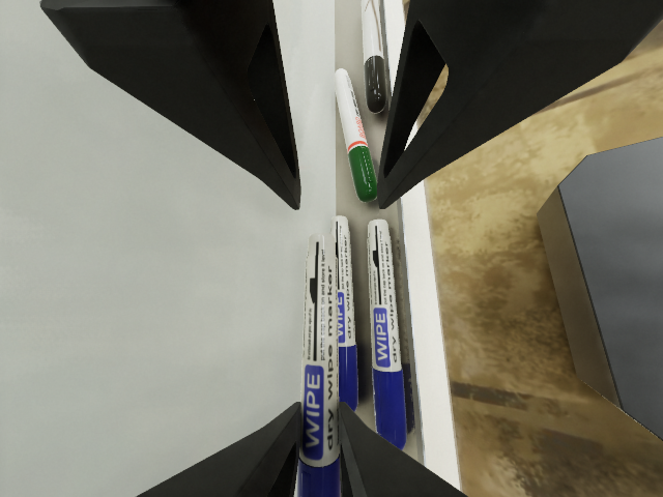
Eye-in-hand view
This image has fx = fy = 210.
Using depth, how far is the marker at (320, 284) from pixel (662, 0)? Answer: about 9.8 centimeters
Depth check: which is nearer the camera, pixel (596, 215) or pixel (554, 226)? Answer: pixel (596, 215)
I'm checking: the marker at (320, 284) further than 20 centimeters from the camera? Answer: no
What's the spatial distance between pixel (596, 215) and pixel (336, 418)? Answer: about 72.3 centimeters
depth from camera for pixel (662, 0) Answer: about 2.6 centimeters
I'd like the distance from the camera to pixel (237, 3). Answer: about 4.3 centimeters
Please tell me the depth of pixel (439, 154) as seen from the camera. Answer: about 5.6 centimeters
